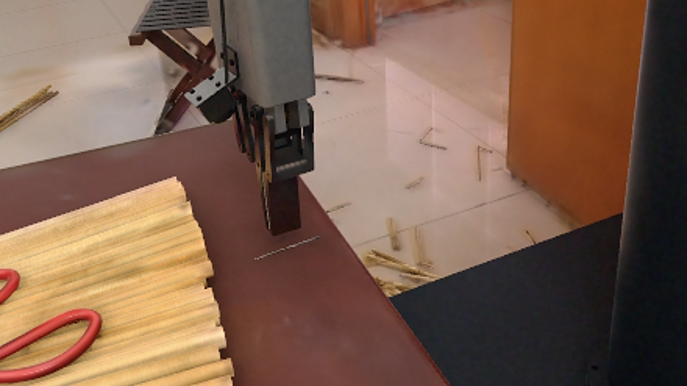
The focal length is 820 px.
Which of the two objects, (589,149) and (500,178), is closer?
(589,149)

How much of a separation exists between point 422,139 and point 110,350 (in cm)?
130.9

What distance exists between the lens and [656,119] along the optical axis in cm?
58.7

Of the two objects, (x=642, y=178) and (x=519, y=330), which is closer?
(x=642, y=178)

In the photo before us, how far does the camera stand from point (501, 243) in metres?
1.411

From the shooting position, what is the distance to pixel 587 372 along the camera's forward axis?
758 millimetres

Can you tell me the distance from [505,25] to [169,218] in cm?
189.9

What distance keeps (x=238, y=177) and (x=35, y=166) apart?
0.215 m

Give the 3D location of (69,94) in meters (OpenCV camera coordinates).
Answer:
(-0.732, -0.262, 2.152)

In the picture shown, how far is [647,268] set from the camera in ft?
2.099

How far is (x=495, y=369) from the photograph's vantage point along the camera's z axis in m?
0.787

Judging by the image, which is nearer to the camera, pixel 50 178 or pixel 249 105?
pixel 249 105

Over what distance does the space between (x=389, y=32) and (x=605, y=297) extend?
1.645 m

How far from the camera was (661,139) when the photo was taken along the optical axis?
58.8 cm

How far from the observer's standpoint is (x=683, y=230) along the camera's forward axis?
0.598 metres

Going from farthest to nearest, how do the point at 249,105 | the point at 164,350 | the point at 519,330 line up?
the point at 519,330 > the point at 249,105 > the point at 164,350

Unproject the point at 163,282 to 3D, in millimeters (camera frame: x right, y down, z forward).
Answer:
(-127, 63, 574)

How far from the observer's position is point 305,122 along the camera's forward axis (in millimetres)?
545

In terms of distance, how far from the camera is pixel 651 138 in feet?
1.959

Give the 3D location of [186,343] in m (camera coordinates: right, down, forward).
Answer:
(-0.098, 0.093, 0.508)

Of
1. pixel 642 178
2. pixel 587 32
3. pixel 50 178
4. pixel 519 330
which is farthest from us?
pixel 587 32

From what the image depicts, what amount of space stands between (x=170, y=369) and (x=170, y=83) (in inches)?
69.24

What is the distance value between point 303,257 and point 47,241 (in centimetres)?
20.0
